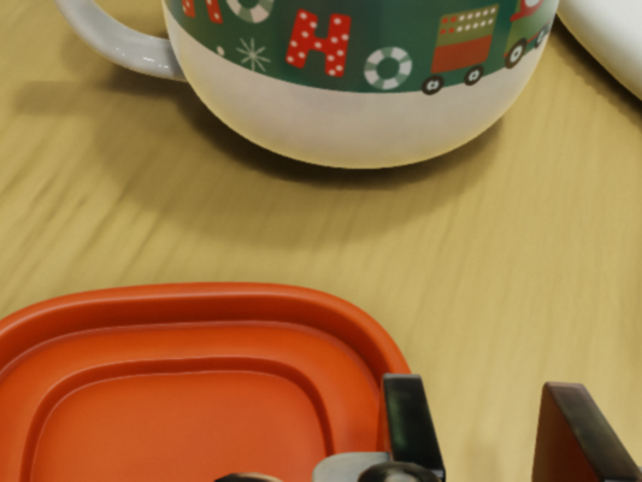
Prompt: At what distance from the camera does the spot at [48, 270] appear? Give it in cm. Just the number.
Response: 24.9

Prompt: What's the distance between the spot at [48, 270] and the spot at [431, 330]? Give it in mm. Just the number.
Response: 104

